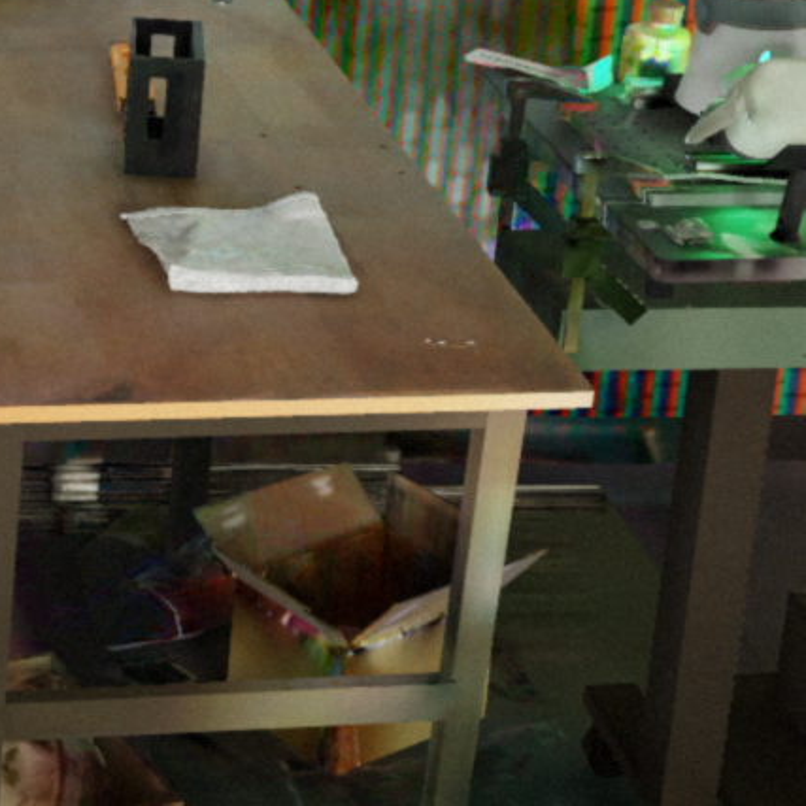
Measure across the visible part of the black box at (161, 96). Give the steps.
Actual span ≈ 8.2 cm
Opposite edges: (124, 94), (201, 100)
Span in pixels = sqrt((201 - 124)^2 + (100 - 94)^2) = 77 px
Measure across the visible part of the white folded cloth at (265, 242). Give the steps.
Actual span ≈ 20.3 cm
Opposite edges: (137, 241), (337, 243)
Span in pixels = sqrt((337 - 137)^2 + (243 - 241)^2) = 200 px
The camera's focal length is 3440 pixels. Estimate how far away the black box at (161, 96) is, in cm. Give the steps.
Depth = focal length * actual span / span in pixels = 3440 * 8.2 / 77 = 366.3 cm
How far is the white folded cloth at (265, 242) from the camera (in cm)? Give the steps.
Depth = focal length * actual span / span in pixels = 3440 * 20.3 / 200 = 349.2 cm
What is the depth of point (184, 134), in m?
3.641
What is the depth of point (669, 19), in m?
3.908
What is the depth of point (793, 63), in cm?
339.4
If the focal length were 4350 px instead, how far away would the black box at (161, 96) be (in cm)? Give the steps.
Depth = focal length * actual span / span in pixels = 4350 * 8.2 / 77 = 463.2 cm
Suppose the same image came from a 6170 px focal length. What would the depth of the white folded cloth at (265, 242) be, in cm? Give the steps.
Depth = focal length * actual span / span in pixels = 6170 * 20.3 / 200 = 626.3 cm
